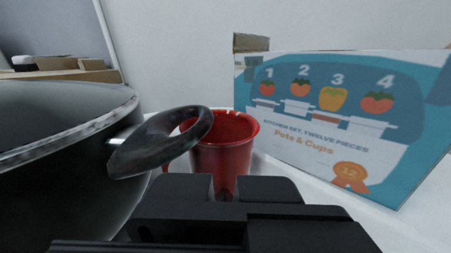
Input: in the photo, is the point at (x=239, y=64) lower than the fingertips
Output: no
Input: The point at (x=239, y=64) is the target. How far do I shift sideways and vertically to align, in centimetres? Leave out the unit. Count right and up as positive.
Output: 2.1, 12.3
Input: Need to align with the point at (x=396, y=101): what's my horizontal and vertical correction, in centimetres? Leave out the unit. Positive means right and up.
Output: 15.8, 9.5
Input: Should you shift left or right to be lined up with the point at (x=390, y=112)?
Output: right
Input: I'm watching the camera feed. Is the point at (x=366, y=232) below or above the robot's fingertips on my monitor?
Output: below
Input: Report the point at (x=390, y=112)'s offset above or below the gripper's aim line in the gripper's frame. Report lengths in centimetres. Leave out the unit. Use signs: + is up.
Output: 8.5
